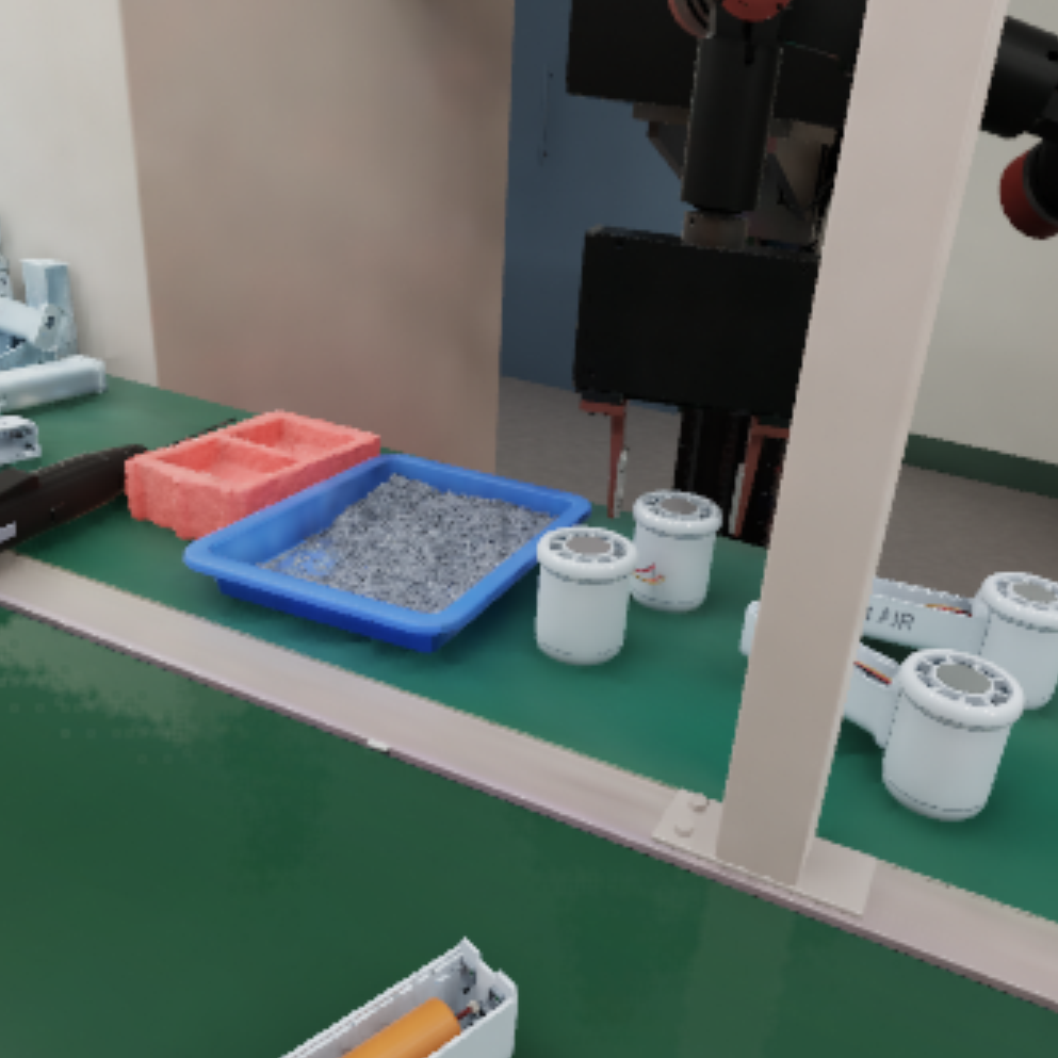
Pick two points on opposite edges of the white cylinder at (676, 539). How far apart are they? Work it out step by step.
Actual size: about 7.7 cm
Edges: (673, 613), (678, 492)
Apparent size = sqrt((678 - 673)^2 + (613 - 492)^2) = 121 px
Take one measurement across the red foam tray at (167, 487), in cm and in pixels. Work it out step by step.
Actual size: about 17.1 cm
Edges: (131, 509), (370, 431)
Apparent size = sqrt((370 - 131)^2 + (509 - 431)^2) = 251 px
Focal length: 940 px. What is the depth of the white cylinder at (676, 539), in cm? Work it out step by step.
Depth = focal length * actual size / apparent size = 940 * 7.7 / 121 = 59.8 cm
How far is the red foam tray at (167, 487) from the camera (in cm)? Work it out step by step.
Depth = focal length * actual size / apparent size = 940 * 17.1 / 251 = 64.0 cm
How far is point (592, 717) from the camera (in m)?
0.48
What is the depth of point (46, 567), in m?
0.55
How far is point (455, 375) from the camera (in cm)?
137.0
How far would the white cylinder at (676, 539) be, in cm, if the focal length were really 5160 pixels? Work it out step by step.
Depth = focal length * actual size / apparent size = 5160 * 7.7 / 121 = 328.4 cm
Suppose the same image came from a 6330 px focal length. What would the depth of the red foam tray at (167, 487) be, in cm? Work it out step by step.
Depth = focal length * actual size / apparent size = 6330 * 17.1 / 251 = 431.2 cm
